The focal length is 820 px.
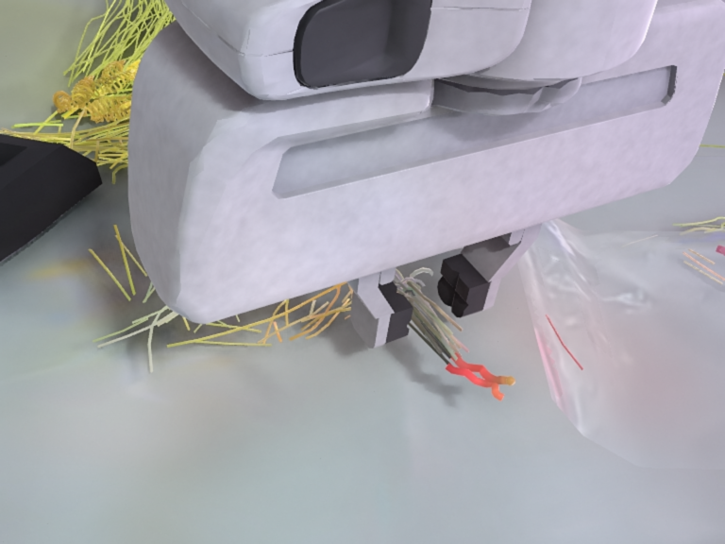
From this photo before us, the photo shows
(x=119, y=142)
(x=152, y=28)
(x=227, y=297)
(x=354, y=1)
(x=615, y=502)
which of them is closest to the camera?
(x=354, y=1)

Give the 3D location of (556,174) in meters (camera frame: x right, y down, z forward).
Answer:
(0.062, -0.031, 0.264)

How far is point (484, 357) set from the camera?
328 mm

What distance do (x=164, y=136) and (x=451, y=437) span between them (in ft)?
0.515

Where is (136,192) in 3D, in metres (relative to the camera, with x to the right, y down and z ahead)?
(-0.061, -0.022, 0.223)

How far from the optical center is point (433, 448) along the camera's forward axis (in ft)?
0.960

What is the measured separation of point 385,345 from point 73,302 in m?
0.126

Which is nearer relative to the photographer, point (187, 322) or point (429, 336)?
point (429, 336)

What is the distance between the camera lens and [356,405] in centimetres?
30.3

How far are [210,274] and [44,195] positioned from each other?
16.7 cm

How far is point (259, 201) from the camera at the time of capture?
0.685 feet

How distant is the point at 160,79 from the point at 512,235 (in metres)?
0.137

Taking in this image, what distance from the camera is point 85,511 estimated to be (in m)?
0.261

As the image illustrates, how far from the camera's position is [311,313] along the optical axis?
0.336 m

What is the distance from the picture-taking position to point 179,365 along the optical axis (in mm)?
309

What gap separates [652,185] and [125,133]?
0.839 feet

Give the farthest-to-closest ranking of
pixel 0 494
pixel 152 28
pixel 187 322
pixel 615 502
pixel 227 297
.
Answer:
1. pixel 152 28
2. pixel 187 322
3. pixel 615 502
4. pixel 0 494
5. pixel 227 297

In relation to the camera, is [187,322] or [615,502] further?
[187,322]

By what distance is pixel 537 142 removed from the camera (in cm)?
25.0

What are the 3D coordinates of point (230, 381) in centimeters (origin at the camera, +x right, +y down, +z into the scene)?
(-4.9, 4.1, 30.6)

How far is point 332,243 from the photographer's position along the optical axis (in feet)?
0.760

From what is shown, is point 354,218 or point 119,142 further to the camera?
point 119,142

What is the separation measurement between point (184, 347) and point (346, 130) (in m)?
0.142
